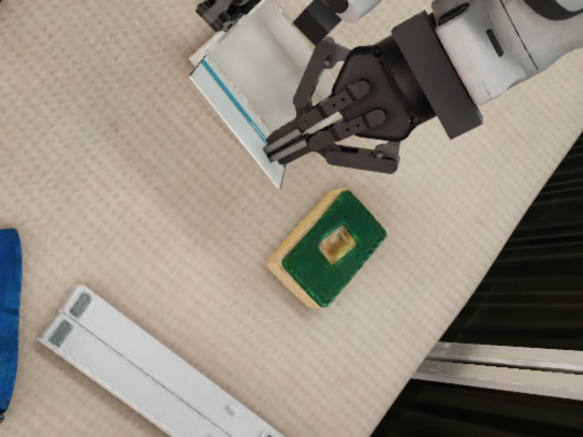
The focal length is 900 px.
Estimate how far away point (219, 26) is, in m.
0.73
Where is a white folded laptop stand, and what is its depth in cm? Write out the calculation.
Location: (74, 335)
Edge pixels: (149, 419), (189, 364)
Apparent size = √((189 − 149)² + (419 − 364)²) = 68 px
Actual size ≈ 6.1 cm
Distance from the camera = focal length × actual size / apparent size = 900 × 6.1 / 68 = 80.7 cm
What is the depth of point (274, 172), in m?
0.77
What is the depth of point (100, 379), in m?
0.78
